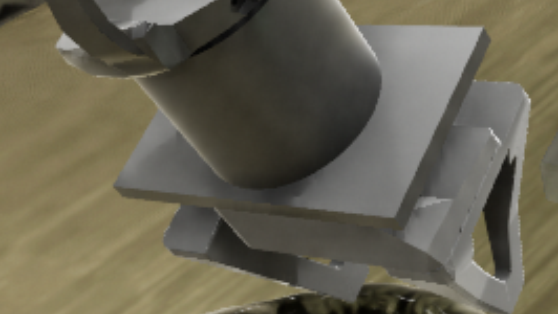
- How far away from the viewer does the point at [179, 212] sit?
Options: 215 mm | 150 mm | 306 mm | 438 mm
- 438 mm
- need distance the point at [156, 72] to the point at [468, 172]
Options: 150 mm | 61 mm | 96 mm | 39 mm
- 96 mm
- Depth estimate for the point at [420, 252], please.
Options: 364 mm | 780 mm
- 364 mm
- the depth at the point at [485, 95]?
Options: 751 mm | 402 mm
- 402 mm
